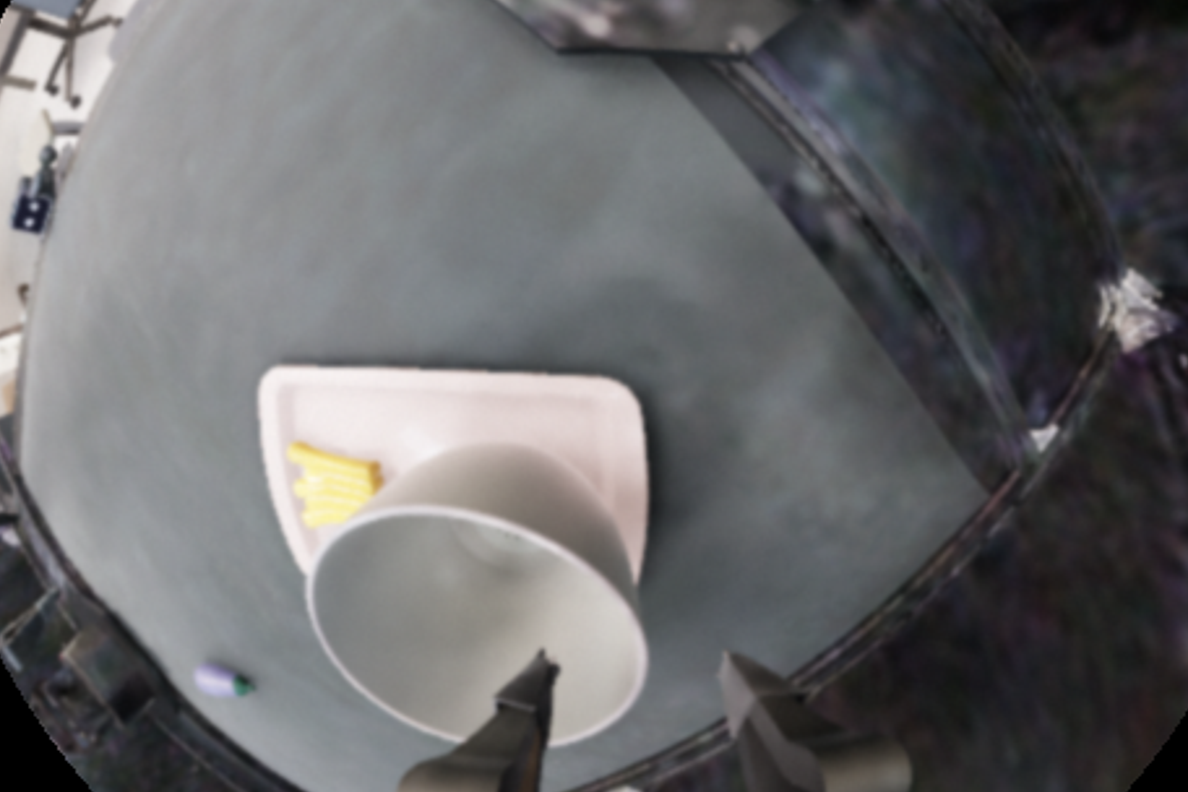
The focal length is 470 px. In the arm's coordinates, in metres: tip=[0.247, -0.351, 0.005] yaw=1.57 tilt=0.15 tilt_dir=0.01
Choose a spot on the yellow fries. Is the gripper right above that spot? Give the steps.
Yellow fries: pixel (329, 478)
Spot straight below the gripper: (638, 655)
Offset right in the picture ≈ -0.166 m
Offset up in the picture ≈ 0.015 m
Picture right, in the arm's axes = (cos(yaw), sin(yaw)) = (cos(1.57), sin(1.57)) = (0.001, 1.000)
Picture up, in the arm's axes = (-sin(yaw), cos(yaw)) = (-1.000, 0.001)
Move = offset right · picture right + offset up · picture up = -0.166 · (0.001, 1.000) + 0.015 · (-1.000, 0.001) = (-0.015, -0.166) m
New position = tip + move = (0.247, -0.351) + (-0.015, -0.166) = (0.232, -0.517) m
Distance to move = √((-0.015)² + (-0.166)²) = 0.167 m
Lined up (within 0.02 m)? 0.167 ≥ 0.02, so no
